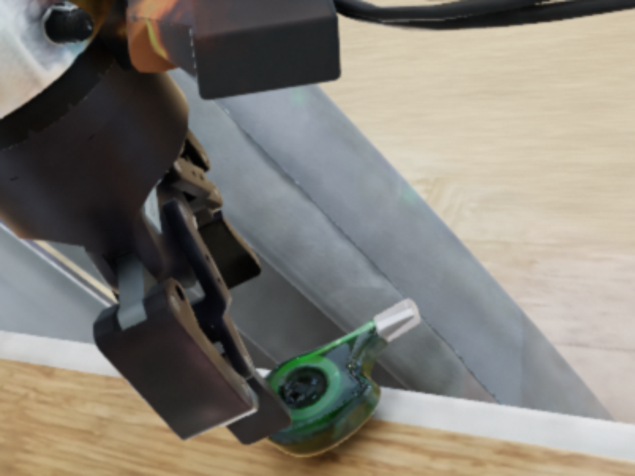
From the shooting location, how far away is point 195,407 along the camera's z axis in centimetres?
40.0

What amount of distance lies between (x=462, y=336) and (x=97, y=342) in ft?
2.018

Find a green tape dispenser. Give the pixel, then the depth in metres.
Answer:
[323,413], 0.502 metres

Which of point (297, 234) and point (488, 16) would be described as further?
point (297, 234)

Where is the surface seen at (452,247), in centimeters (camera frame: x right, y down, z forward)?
(10.4, 0.7, 91.2)

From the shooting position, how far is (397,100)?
6.017 feet

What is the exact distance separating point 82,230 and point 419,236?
523 millimetres

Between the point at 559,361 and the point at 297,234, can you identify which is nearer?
the point at 297,234

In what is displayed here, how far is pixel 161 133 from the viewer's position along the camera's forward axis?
0.388 meters

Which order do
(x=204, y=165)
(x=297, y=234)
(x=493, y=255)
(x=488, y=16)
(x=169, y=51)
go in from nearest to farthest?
(x=488, y=16)
(x=169, y=51)
(x=204, y=165)
(x=297, y=234)
(x=493, y=255)

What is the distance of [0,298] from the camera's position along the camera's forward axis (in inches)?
35.16

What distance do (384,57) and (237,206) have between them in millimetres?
1199

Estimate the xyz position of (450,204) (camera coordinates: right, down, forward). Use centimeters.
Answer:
(18.4, -4.6, 163.7)

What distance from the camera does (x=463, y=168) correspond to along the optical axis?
1663 millimetres

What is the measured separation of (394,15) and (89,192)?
0.387 feet

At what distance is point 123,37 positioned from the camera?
0.364 meters

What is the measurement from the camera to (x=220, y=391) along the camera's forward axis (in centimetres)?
39.7

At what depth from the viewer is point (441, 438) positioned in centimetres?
48.4
